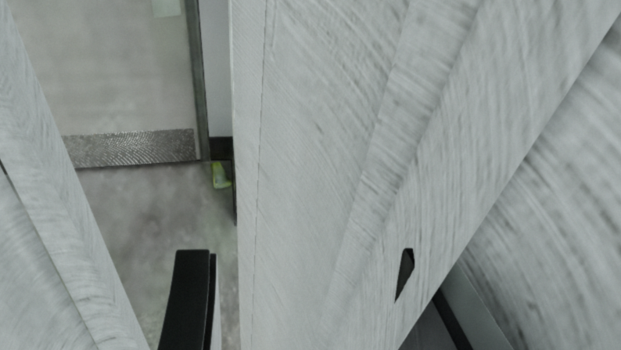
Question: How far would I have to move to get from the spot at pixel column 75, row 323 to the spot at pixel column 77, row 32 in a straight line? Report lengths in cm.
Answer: About 165 cm.

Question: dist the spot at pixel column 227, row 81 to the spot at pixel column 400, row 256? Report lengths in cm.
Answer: About 186 cm.

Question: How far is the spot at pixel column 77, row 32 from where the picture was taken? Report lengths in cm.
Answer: About 156 cm.

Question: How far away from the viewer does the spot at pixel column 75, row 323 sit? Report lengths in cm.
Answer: About 22 cm.

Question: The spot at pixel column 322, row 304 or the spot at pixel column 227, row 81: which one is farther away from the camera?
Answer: The spot at pixel column 227, row 81.

